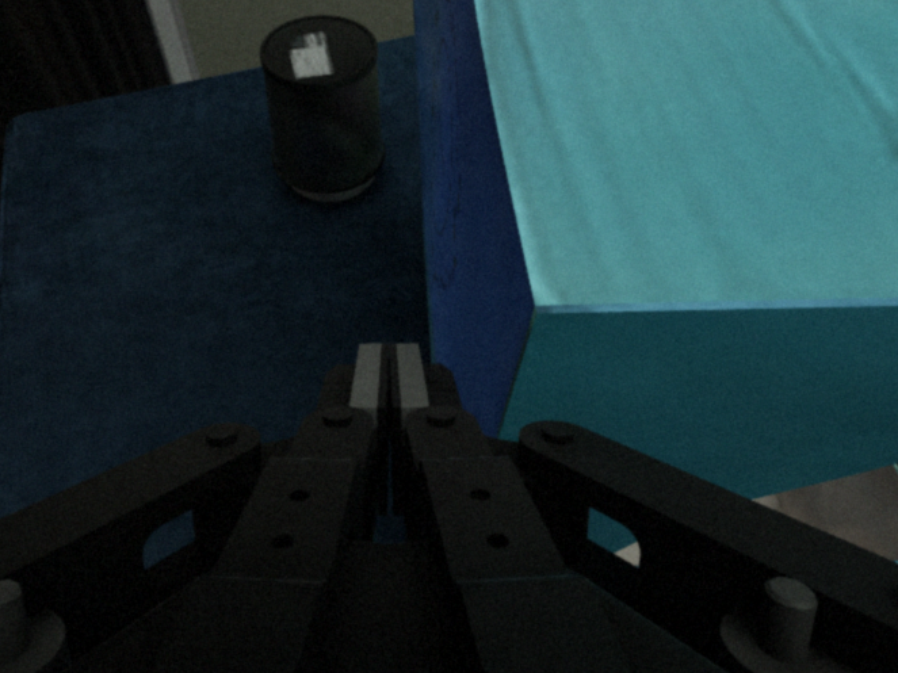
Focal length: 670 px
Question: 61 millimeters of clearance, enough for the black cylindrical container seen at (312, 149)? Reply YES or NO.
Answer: NO

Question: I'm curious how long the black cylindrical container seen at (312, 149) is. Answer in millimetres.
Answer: 125 millimeters

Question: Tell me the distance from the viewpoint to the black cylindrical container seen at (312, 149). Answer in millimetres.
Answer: 474 millimeters

